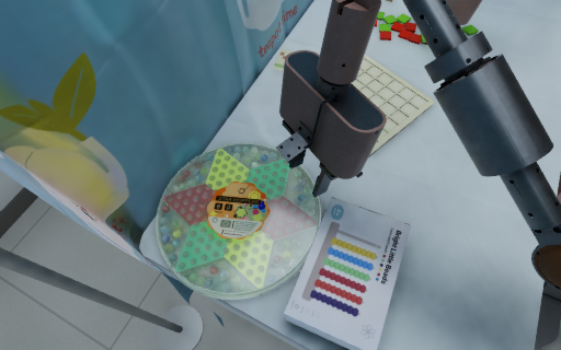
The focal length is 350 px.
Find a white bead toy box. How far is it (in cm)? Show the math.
Location: (345, 267)
Opposite edges: (327, 339), (373, 211)
Size in the image = √((373 - 327)² + (339 - 211)²) = 136 px
Physical size ≈ 19.2 cm
Depth = focal length · physical size / size in the image = 350 · 19.2 / 136 = 49.4 cm
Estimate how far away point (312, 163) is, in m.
0.653
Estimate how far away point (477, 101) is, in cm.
28.5
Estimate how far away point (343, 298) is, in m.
0.472
